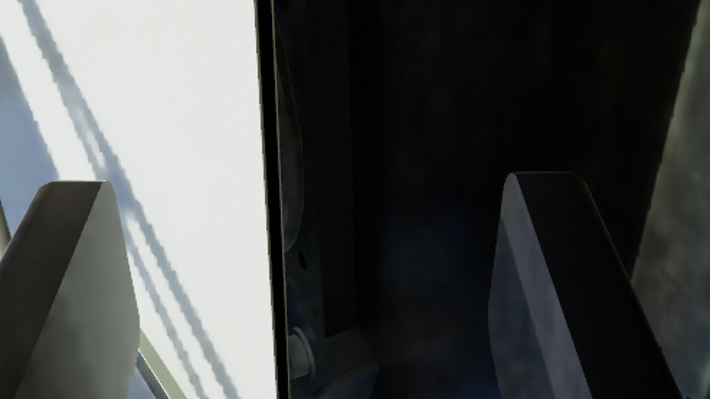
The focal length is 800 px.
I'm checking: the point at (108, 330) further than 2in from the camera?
Yes.
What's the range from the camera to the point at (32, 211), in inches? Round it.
Around 3in.
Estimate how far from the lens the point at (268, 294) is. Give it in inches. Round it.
Around 4in.
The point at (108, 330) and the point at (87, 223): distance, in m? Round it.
Around 0.01m.
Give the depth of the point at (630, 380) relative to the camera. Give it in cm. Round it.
Around 5cm.
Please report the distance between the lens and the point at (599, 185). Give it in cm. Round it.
Around 12cm.
